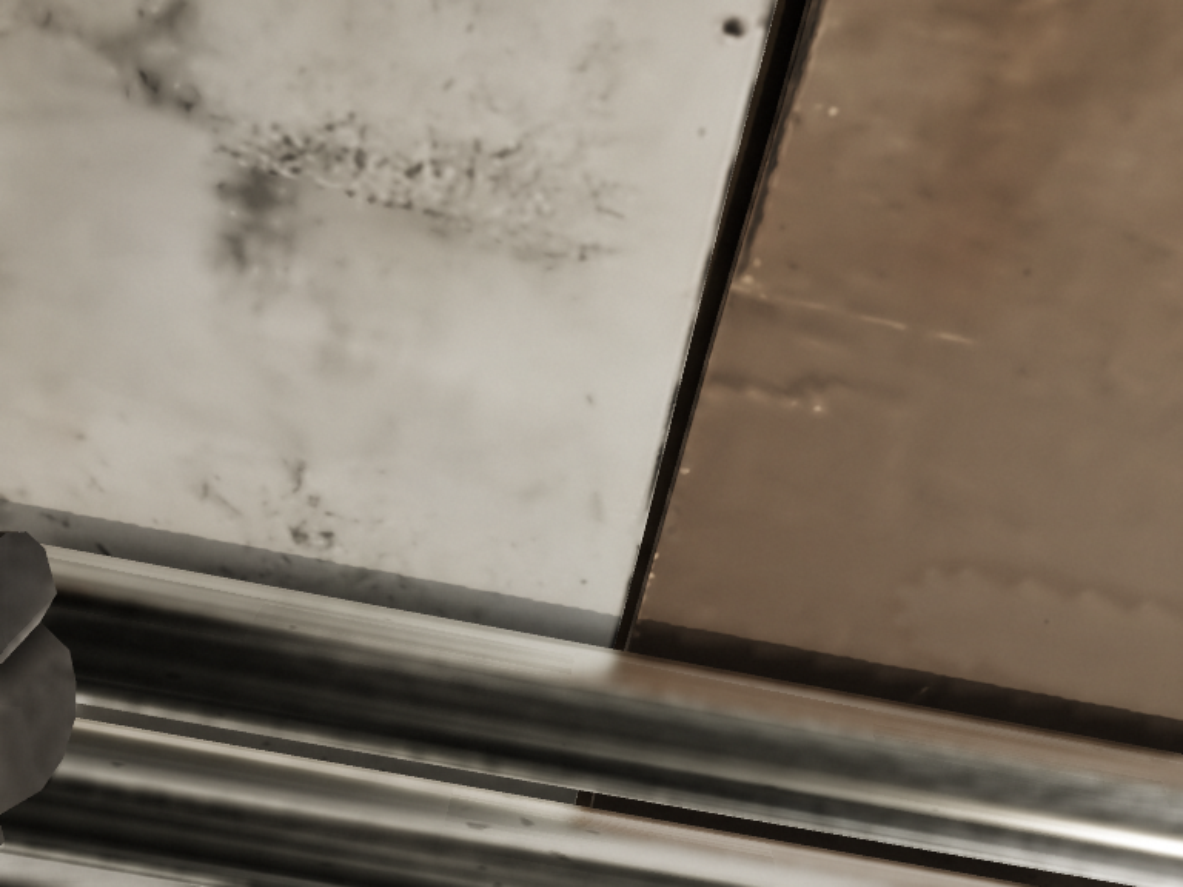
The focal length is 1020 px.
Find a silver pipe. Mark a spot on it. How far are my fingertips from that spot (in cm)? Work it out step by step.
Where the fingertips would meet: pixel (631, 612), depth ≈ 7.1 cm
Silver pipe: pixel (881, 789), depth ≈ 37.1 cm
Forward = object depth − fingertip depth = 37.1 − 7.1 = 30.0 cm
Right of the fingertips ≈ 10.3 cm
Down from the fingertips ≈ 11.4 cm
Distance = √(forward² + right² + down²) = √(30.0² + 10.3² + 11.4²) = 33.7 cm
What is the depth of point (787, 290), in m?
0.356
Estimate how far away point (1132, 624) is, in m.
0.405
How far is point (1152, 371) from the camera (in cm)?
36.6
